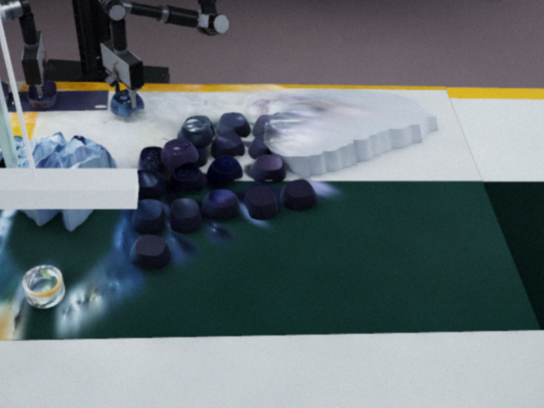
Looking from the camera, how much further away is the spot at 393,73 than the dark mat at 65,97? Answer in meters. -> 1.51
Looking from the camera, how much further away is the spot at 386,145 than the spot at 457,357? Answer in meters. -> 0.48
Say the depth of the plastic wrap at 388,122. Answer in meters. -> 2.14
How far away does the dark rounded housing at 123,98 sit from the point where this was shot? Answer in meters. -> 2.14
please estimate depth for the spot at 174,143
Answer in meters. -> 1.99
